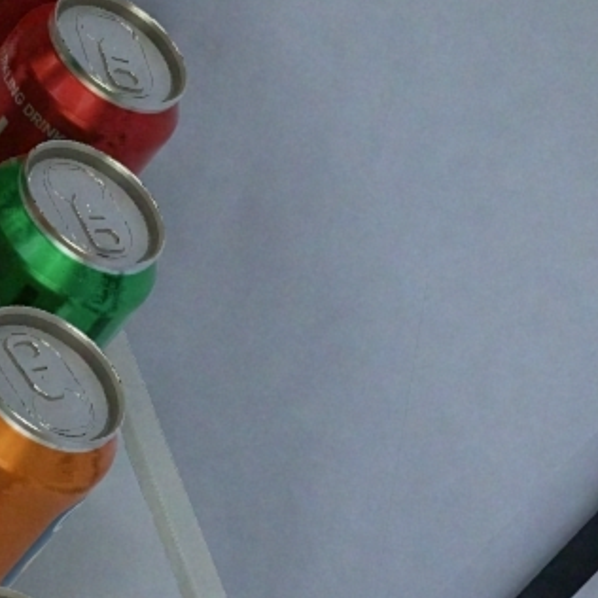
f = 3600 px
Tell me the distance between the camera and the point at (89, 103). Roughly is fine.

about 4 feet

Quick one: depth of the point at (120, 127)? Roughly is fine.

about 4 feet

The point at (182, 74) — depth? Roughly is fine.

about 4 feet

what is distance of the point at (29, 275) to the camera
Roughly is fine.

about 4 feet

The point at (125, 72) — depth? Roughly is fine.

about 4 feet

